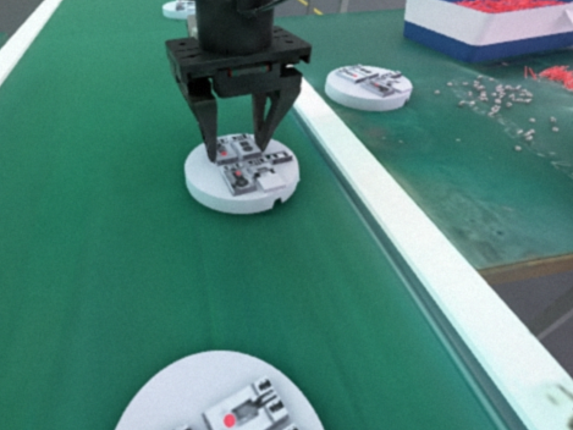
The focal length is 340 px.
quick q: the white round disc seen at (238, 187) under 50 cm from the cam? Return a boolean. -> true
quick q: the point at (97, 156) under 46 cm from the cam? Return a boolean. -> true
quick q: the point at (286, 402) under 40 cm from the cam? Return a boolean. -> true
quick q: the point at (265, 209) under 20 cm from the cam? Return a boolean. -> false
